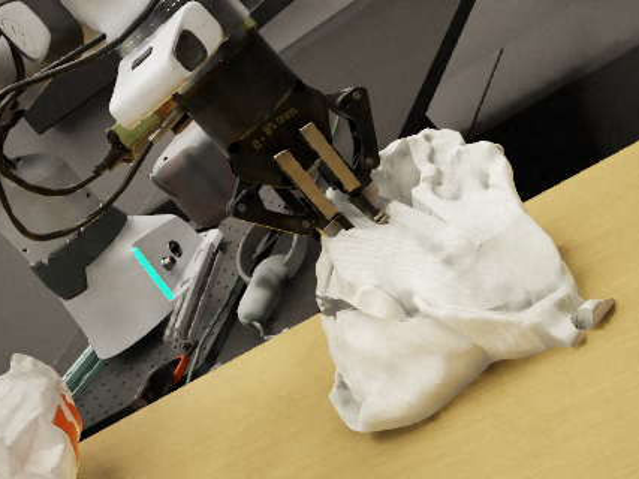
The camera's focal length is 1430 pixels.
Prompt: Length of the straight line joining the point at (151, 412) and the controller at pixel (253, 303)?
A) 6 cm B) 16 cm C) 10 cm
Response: B

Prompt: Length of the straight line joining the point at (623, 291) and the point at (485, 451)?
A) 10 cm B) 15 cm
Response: B

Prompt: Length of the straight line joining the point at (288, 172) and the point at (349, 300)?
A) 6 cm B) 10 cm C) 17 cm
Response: B

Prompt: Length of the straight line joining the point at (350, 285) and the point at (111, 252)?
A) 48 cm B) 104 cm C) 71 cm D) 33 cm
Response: C

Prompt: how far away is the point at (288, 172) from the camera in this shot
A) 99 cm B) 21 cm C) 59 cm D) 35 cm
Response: A

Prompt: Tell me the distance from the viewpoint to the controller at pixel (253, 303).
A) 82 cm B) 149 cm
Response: B

